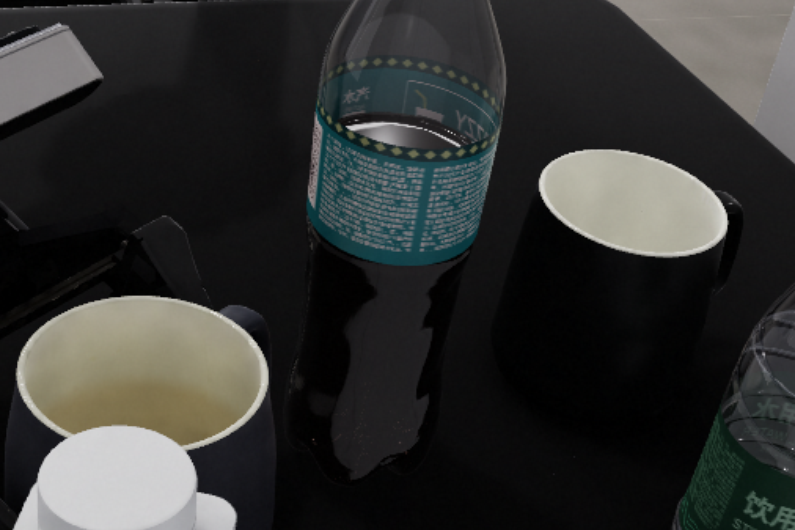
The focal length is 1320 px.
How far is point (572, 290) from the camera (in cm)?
54.3
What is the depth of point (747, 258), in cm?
71.1
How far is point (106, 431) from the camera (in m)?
0.350
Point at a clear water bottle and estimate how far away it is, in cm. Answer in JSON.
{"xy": [775, 508], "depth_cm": 46.0}
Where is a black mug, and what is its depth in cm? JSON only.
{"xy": [621, 346], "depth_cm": 55.1}
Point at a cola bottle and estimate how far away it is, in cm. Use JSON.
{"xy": [363, 368], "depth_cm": 48.2}
